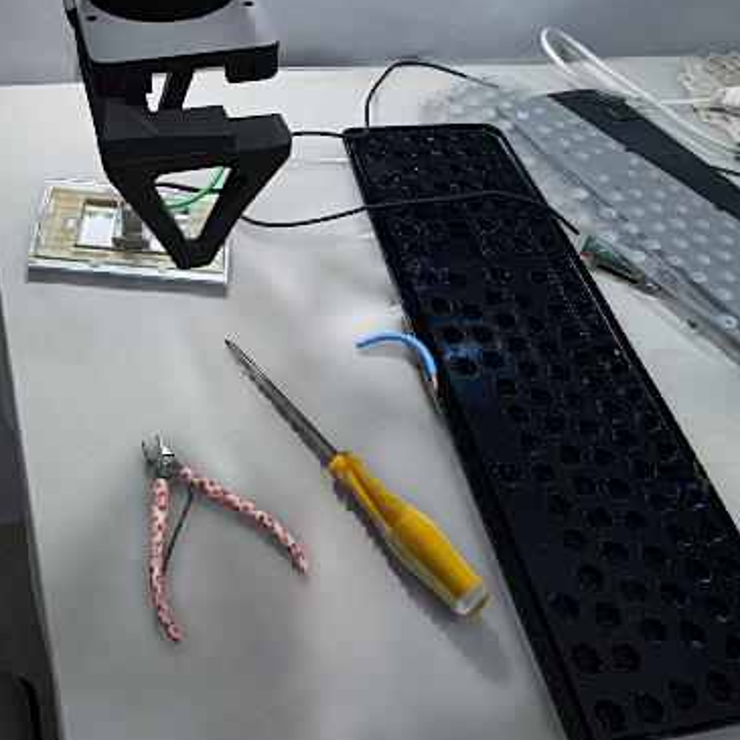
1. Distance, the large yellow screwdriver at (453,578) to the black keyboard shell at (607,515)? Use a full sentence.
The direct distance between the large yellow screwdriver at (453,578) and the black keyboard shell at (607,515) works out to 10.4 centimetres.
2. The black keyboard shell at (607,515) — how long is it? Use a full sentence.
Tip to tip, the black keyboard shell at (607,515) measures about 34.4 centimetres.
